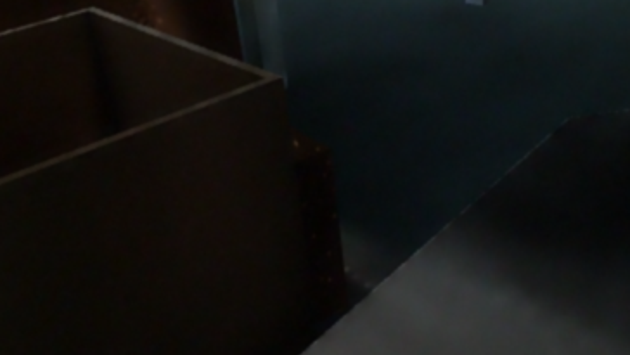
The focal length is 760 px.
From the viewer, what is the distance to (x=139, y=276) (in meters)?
0.306

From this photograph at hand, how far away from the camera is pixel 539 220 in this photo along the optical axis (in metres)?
0.321

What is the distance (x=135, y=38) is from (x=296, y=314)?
168 mm

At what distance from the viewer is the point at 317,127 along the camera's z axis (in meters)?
1.038

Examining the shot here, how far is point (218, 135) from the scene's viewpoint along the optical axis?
30.9 centimetres

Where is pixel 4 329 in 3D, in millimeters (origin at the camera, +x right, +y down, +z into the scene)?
(-113, 56, 277)

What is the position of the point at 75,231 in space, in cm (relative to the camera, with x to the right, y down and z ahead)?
(-8.9, 2.0, 28.2)

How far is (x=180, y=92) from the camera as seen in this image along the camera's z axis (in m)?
0.390

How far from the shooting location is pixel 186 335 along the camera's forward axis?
0.331m

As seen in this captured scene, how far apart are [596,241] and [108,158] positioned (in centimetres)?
19.2

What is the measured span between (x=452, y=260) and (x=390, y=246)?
0.468 m

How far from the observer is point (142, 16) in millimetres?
758

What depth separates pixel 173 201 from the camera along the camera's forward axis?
0.305 metres

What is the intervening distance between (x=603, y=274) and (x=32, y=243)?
21.0 cm

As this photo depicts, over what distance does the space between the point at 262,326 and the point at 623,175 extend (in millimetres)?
180

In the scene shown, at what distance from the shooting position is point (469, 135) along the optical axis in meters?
0.967

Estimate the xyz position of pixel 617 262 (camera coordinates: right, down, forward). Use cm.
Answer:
(11.6, 3.3, 29.0)
